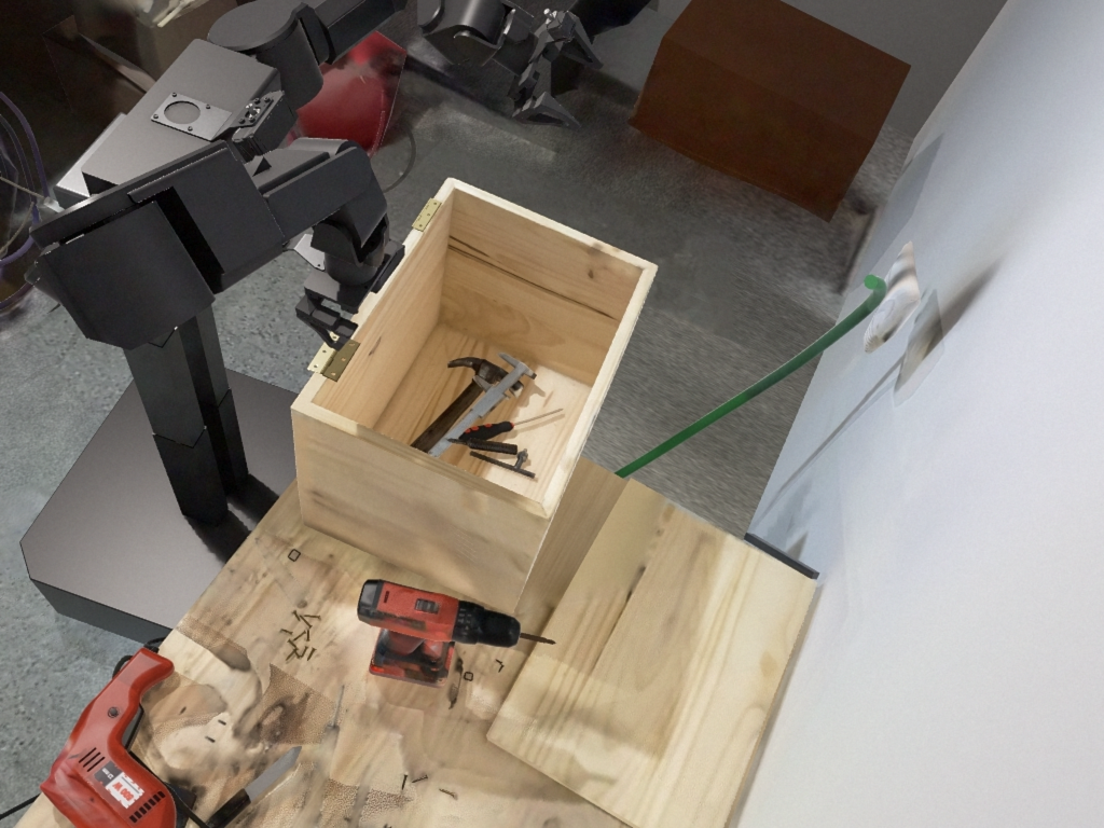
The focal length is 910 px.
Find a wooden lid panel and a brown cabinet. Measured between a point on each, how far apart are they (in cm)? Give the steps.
Wooden lid panel: at (658, 636), depth ≈ 135.5 cm
Brown cabinet: at (769, 70), depth ≈ 235.6 cm
Difference across the image ≈ 128.9 cm
Depth difference = 235.6 - 135.5 = 100.1 cm
Straight-line distance = √(difference across the image² + depth difference²) = √(128.9² + 100.1²) = 163.2 cm
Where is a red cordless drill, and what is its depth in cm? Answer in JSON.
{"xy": [419, 642], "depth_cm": 116.2}
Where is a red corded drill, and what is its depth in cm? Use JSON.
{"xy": [96, 748], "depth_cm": 111.1}
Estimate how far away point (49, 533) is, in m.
1.873
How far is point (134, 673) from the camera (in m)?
1.175
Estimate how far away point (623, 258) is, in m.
1.324
